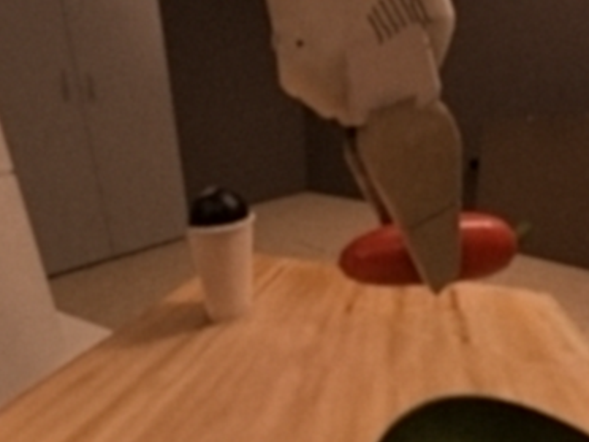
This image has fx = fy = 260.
Depth of the spot at pixel (7, 387) from the viewer, in millimeters?
~499mm
How do the white cup seen at (227, 293) and the spot at pixel (148, 114) compare, which is closer to the camera?
The white cup seen at (227, 293)
Looking at this photo, what's the depth of the spot at pixel (521, 176), in millimeters?
~1261mm
How far back from the spot at pixel (91, 68) is the spot at pixel (157, 141) along the optical axis, in millimeters?
~289mm
Distance of the spot at pixel (380, 263) from the lens, in millimeters?
~154mm
